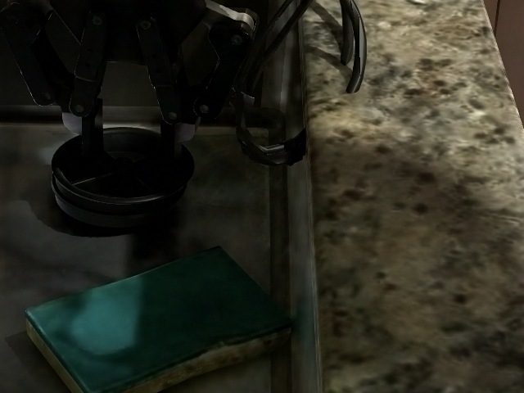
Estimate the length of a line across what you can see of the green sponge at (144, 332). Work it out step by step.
True span ≈ 11.7 cm
Endpoints: (50, 364), (266, 293)
Apparent span = sqrt((266 - 50)^2 + (364 - 293)^2) = 227 px
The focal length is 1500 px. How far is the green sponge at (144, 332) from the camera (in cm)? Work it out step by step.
Depth = focal length * true span / apparent span = 1500 * 11.7 / 227 = 77.3 cm
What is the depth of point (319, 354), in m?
0.510
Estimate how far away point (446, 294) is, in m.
0.535
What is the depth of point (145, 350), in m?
0.722
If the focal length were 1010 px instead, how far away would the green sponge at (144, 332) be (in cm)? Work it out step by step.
Depth = focal length * true span / apparent span = 1010 * 11.7 / 227 = 52.1 cm
